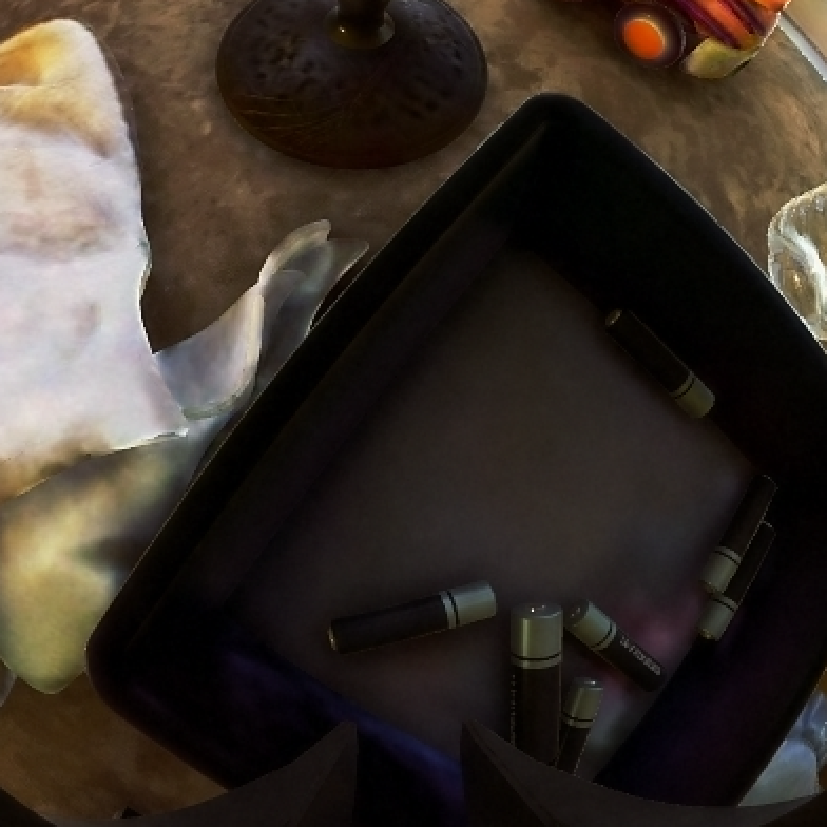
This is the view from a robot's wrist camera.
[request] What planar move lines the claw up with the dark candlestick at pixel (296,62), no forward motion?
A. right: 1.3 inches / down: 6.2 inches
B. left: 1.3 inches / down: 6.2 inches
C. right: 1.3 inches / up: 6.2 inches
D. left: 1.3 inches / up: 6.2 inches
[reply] D
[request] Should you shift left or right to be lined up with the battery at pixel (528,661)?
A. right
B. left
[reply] A
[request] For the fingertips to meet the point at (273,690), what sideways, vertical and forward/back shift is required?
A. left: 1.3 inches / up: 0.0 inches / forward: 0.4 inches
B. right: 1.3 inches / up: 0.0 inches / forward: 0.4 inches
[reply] A
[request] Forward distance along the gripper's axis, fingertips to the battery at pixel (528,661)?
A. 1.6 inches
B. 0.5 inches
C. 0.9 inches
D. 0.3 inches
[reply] C
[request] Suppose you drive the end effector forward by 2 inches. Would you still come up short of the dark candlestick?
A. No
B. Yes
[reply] B
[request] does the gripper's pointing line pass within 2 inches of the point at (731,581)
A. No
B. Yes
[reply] A
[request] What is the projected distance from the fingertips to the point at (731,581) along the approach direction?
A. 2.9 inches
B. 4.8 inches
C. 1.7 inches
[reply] C
